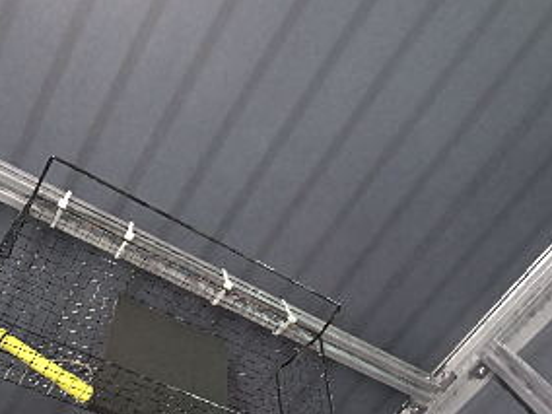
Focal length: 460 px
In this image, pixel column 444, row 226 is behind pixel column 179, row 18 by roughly 14.8 cm.
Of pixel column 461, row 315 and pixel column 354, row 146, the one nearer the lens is pixel column 354, row 146.
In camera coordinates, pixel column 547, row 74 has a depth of 54.4 cm.
